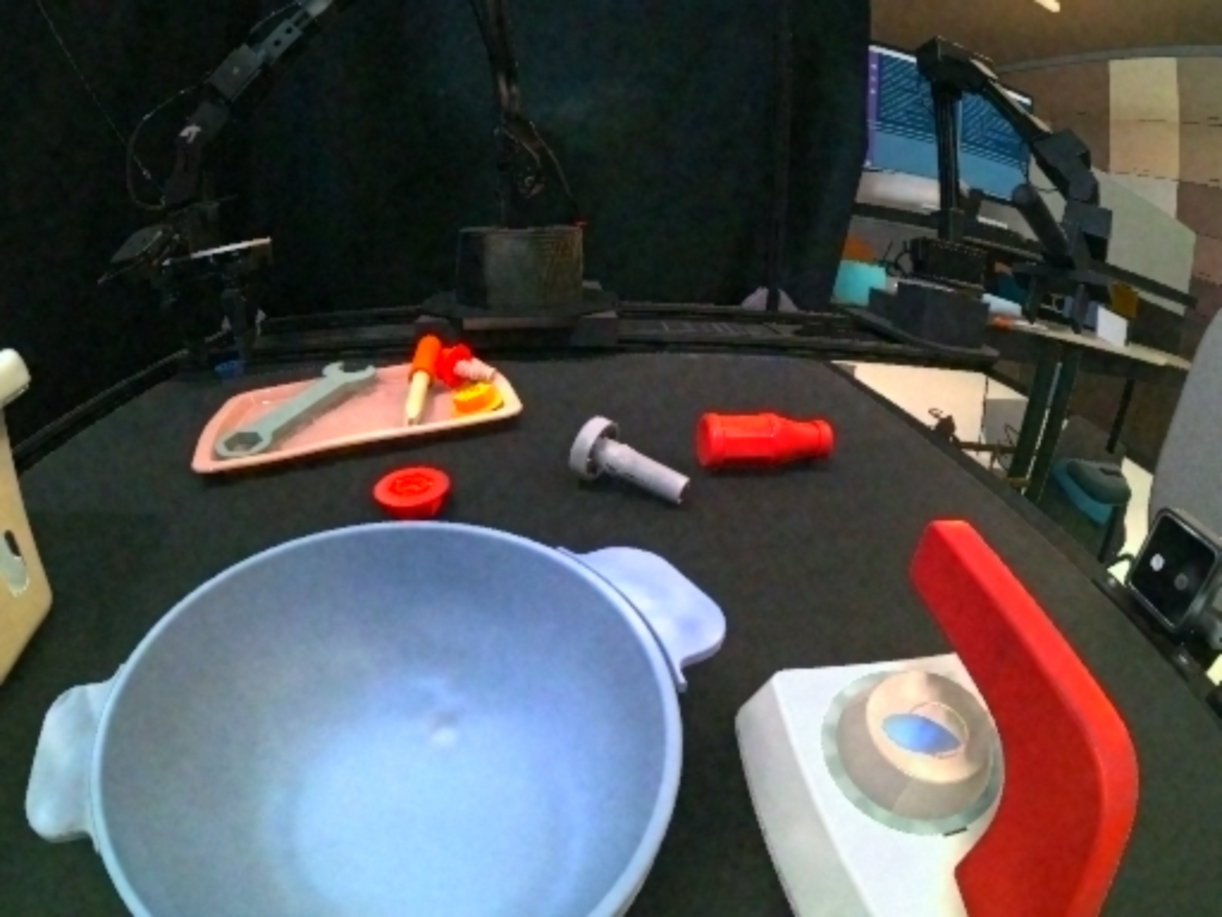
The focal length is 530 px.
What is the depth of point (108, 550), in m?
0.184
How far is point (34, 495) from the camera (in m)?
0.218
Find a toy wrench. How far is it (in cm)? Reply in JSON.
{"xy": [299, 404], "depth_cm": 32.2}
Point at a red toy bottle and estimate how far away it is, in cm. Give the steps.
Location: (721, 450)
Edges: (764, 413), (764, 467)
Span in pixels = 467 - 413 = 54 px
Actual span ≈ 2.9 cm
Distance = focal length × actual span / span in pixels = 530 × 2.9 / 54 = 28.5 cm
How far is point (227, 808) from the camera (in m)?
0.085
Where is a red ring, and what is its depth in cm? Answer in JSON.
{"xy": [426, 483], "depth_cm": 23.8}
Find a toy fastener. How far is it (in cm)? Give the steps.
Location: (588, 450)
Edges: (575, 439), (684, 494)
Span in pixels = √((684 - 575)² + (494 - 439)²) = 122 px
Actual span ≈ 5.9 cm
Distance = focal length × actual span / span in pixels = 530 × 5.9 / 122 = 25.6 cm
